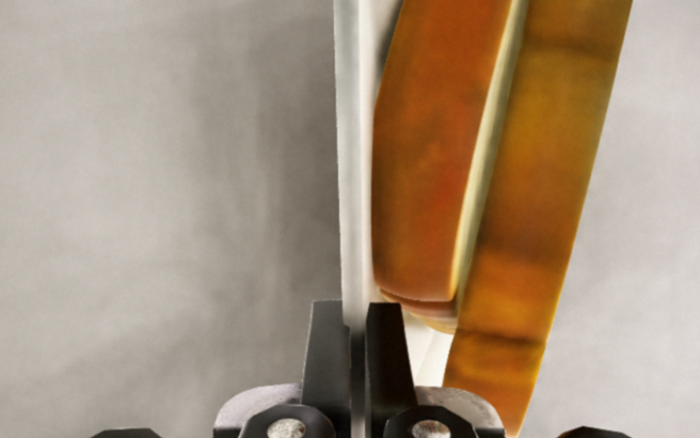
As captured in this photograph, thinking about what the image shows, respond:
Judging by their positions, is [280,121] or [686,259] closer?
[280,121]

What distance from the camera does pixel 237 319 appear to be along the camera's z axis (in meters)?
0.13

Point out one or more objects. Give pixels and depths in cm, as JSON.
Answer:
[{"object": "bread slice", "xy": [534, 144], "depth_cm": 12.2}]

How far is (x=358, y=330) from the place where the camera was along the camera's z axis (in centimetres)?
10.2

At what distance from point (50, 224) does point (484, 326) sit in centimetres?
9.0

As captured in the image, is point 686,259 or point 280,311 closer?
point 280,311

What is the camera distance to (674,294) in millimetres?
294

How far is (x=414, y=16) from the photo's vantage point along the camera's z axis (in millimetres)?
109

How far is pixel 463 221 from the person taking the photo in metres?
0.11

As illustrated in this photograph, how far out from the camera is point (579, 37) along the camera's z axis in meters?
0.12

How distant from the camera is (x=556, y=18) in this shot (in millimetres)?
119

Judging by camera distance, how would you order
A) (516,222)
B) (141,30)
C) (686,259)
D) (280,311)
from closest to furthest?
(141,30) → (516,222) → (280,311) → (686,259)

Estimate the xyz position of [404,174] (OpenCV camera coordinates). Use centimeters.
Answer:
(1.0, -0.8, 10.6)

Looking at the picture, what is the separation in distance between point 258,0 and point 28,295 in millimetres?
73

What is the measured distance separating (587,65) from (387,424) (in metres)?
0.09

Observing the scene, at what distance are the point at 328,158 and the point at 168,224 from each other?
2.29 inches

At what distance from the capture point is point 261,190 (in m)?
0.13

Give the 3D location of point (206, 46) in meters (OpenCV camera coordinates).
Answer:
(-0.027, -0.033, 0.110)
